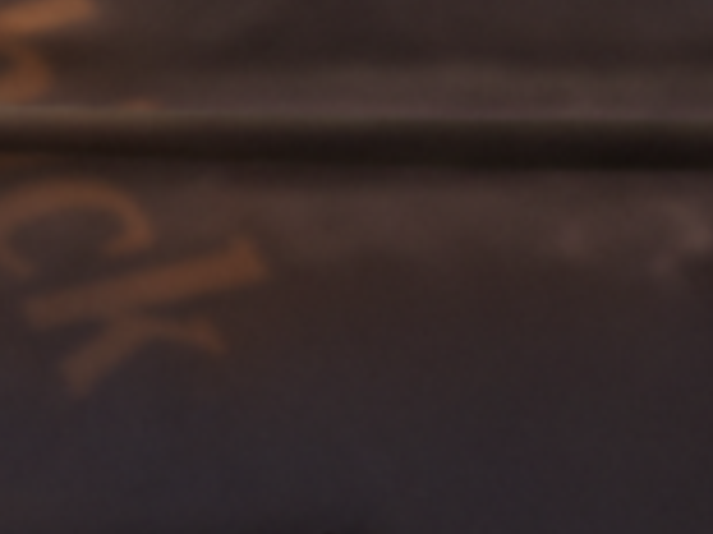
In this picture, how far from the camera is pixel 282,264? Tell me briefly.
It's 58 centimeters away.
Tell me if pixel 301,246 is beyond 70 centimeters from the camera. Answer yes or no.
no
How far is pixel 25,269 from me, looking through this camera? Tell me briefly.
It's 60 centimeters away.
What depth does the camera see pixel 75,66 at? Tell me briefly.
Close to 61 centimeters.
